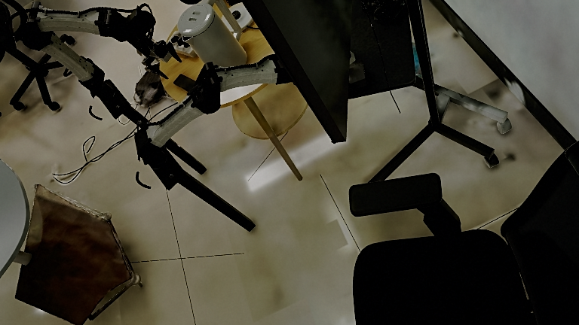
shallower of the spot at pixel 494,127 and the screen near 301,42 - The screen near 301,42
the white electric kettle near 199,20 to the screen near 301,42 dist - 76 centimetres
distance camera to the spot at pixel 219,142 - 238 centimetres
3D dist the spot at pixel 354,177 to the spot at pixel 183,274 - 94 centimetres
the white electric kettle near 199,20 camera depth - 139 centimetres
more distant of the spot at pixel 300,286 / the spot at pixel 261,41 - The spot at pixel 300,286
